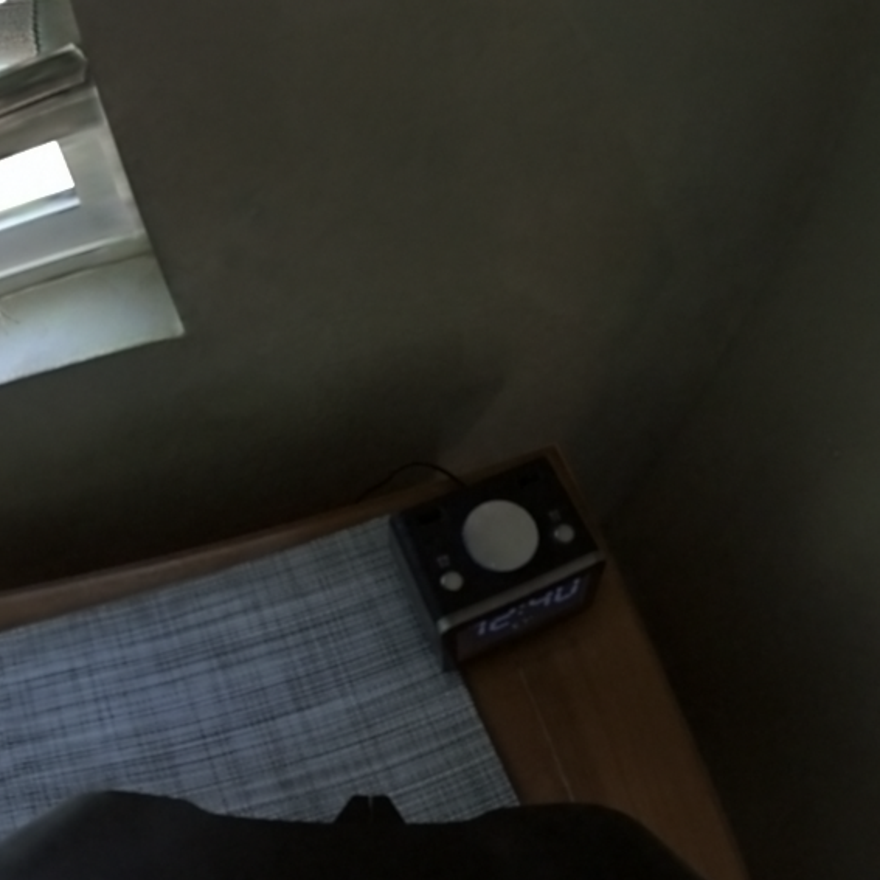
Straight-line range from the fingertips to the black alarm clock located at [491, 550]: 8in.
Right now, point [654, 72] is 13in from the gripper tips.
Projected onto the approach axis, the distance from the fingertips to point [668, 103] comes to 8in.
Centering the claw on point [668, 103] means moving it 6in right and 9in up.
